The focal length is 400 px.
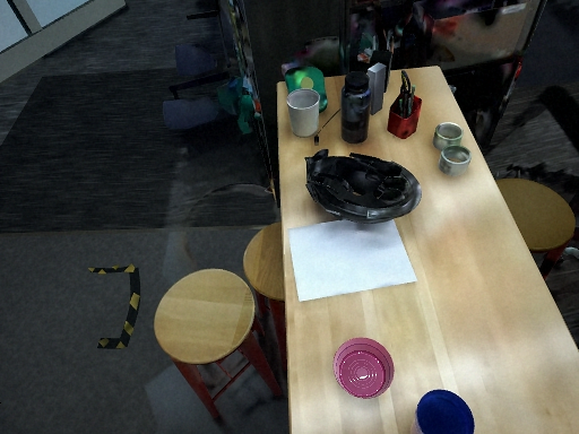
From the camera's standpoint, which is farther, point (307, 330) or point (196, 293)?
point (196, 293)

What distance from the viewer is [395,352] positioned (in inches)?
33.81

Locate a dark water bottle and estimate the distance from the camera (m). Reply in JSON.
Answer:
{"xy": [357, 110], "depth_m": 1.159}

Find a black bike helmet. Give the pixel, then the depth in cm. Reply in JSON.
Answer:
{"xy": [346, 171], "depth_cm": 107.8}

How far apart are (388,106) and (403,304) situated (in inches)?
28.63

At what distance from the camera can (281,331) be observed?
1.491 m

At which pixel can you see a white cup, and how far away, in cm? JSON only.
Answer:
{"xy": [307, 127], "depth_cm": 126.5}

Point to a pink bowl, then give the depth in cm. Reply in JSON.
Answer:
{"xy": [372, 374], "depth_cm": 83.0}

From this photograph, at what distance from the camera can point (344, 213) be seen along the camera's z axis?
975 mm

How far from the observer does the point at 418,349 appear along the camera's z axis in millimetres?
857

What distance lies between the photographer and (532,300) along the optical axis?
904 millimetres

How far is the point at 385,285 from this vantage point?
3.132ft

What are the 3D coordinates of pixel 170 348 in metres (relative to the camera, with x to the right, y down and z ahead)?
(-0.365, 0.403, 1.237)

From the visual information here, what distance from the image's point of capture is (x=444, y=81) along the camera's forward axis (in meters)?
1.423

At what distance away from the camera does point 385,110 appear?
135.6 cm

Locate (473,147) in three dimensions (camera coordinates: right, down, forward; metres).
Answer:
(0.552, -0.209, 1.213)

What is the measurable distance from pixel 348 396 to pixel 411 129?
2.646ft

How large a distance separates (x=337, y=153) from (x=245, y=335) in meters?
0.629

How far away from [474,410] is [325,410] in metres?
0.286

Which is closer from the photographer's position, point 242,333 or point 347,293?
point 347,293
